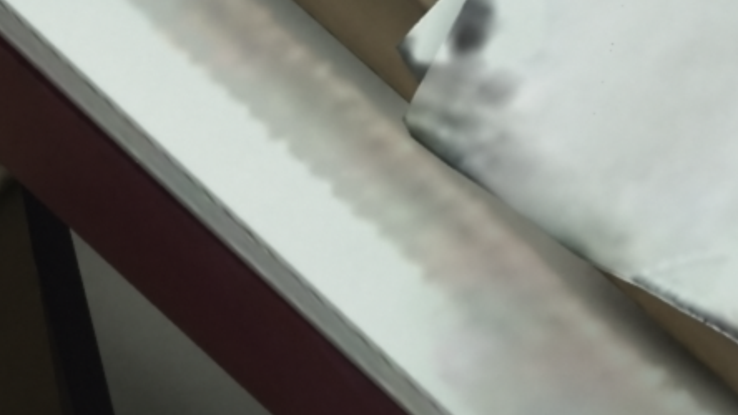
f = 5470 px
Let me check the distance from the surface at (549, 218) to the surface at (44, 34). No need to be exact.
0.2 meters

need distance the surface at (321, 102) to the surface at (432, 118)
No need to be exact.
0.1 meters

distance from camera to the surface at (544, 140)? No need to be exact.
1.4 meters

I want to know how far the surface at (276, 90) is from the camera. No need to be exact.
1.6 meters

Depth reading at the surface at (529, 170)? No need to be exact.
1.4 meters

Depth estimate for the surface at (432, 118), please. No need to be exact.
1.5 meters

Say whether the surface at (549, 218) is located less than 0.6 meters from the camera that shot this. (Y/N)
N

